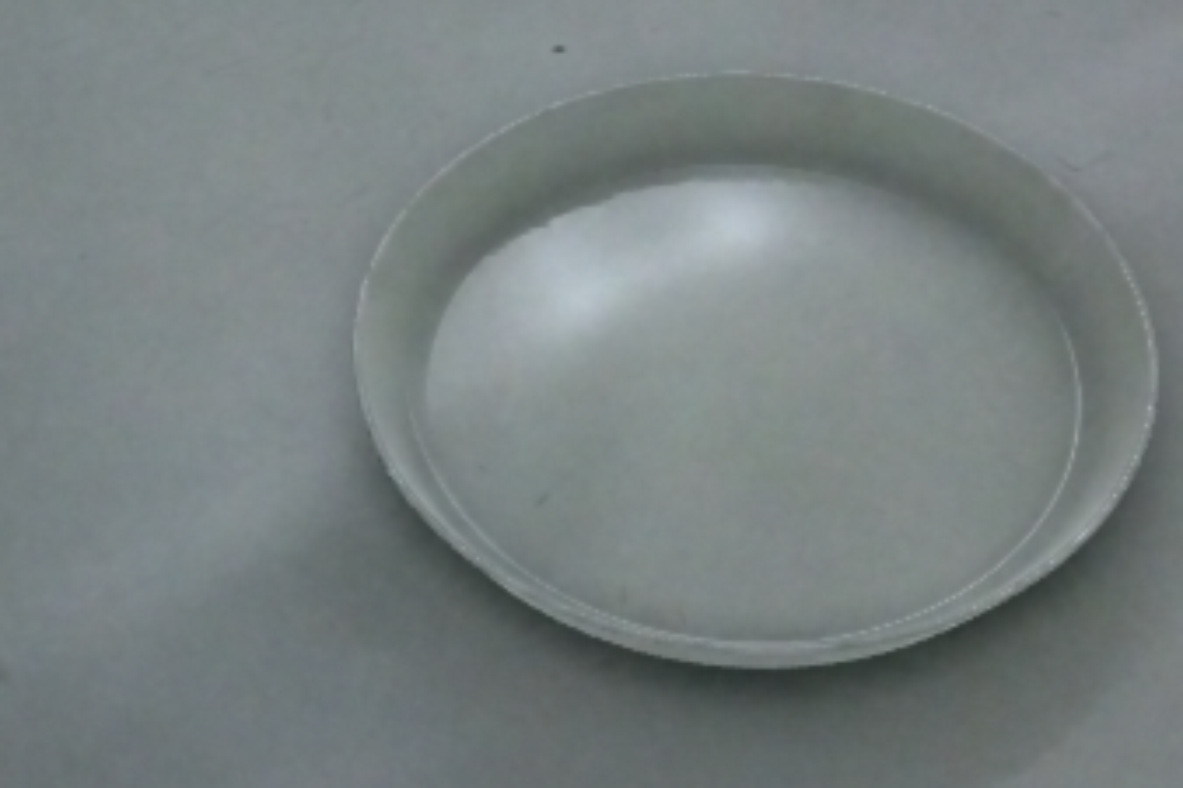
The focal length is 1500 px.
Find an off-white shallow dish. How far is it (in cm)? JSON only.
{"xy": [586, 337], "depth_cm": 37.2}
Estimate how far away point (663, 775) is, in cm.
30.0
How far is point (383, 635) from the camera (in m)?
0.323
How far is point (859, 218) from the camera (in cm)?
39.8
